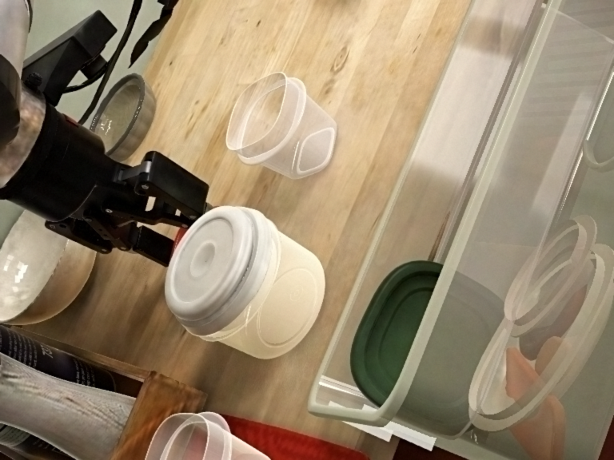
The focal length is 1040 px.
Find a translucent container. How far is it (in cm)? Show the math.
Location: (263, 320)
Edge pixels: (238, 349), (304, 248)
Size in pixels = √((304 − 238)² + (349 − 248)²) = 121 px
Physical size ≈ 8.3 cm
Distance = focal length × physical size / size in pixels = 1040 × 8.3 / 121 = 71.3 cm
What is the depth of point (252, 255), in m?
0.671
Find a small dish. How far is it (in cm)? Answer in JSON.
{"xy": [121, 129], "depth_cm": 107.3}
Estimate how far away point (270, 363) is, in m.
0.729
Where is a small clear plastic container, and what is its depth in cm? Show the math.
Location: (292, 132)
Edge pixels: (233, 109), (334, 140)
Size in pixels = √((334 − 233)² + (140 − 109)²) = 106 px
Physical size ≈ 8.2 cm
Distance = focal length × physical size / size in pixels = 1040 × 8.2 / 106 = 80.5 cm
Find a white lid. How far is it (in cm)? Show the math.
Location: (206, 271)
Edge pixels: (186, 329), (248, 207)
Size in pixels = √((248 − 186)² + (329 − 207)²) = 137 px
Physical size ≈ 9.1 cm
Distance = focal length × physical size / size in pixels = 1040 × 9.1 / 137 = 69.1 cm
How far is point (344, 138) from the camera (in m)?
0.786
